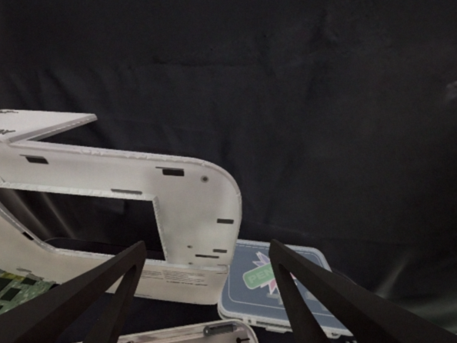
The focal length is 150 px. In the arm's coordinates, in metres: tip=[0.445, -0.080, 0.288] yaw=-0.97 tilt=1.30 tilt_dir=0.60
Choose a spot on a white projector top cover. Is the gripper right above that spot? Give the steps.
White projector top cover: pixel (205, 254)
Going straight down, the gripper lands at: (206, 317)
Error right in the picture: about -0.001 m
Error up in the picture: about 0.009 m
Picture right, in the arm's axes = (cos(yaw), sin(yaw)) = (cos(-0.97), sin(-0.97)) = (0.565, -0.825)
Picture up, in the arm's axes = (-sin(yaw), cos(yaw)) = (0.825, 0.565)
Move = error right * picture right + error up * picture up = -0.001 * (0.565, -0.825) + 0.009 * (0.825, 0.565) = (0.007, 0.006) m
Target = tip + move = (0.445, -0.080) + (0.007, 0.006) = (0.452, -0.074) m
Length of the move = sqrt(0.007^2 + 0.006^2) = 0.009 m
Lined up (within 0.02 m)? 0.009 < 0.02, so yes
